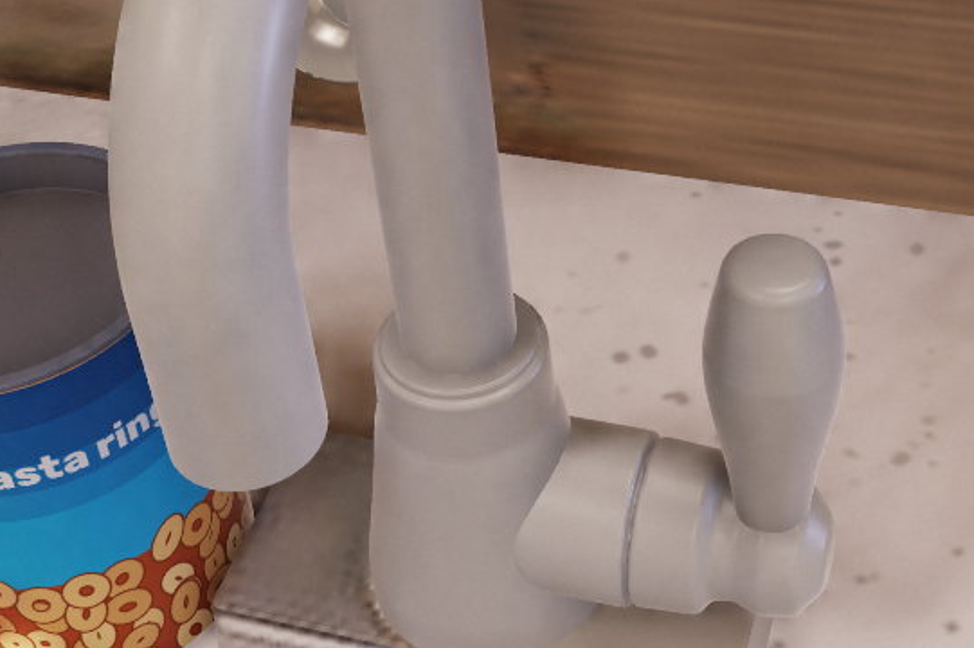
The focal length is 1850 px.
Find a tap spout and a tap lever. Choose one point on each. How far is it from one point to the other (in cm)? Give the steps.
Tap spout: pixel (423, 83), depth ≈ 26.0 cm
Tap lever: pixel (767, 330), depth ≈ 27.0 cm
Difference in the image plane ≈ 6.1 cm
Depth difference = 27.0 − 26.0 = 1.0 cm
Straight-line distance = √(difference in the image plane² + depth difference²) = √(6.1² + 1.0²) = 6.2 cm
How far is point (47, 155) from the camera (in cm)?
34.4
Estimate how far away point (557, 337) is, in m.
0.408
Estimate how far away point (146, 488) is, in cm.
32.4
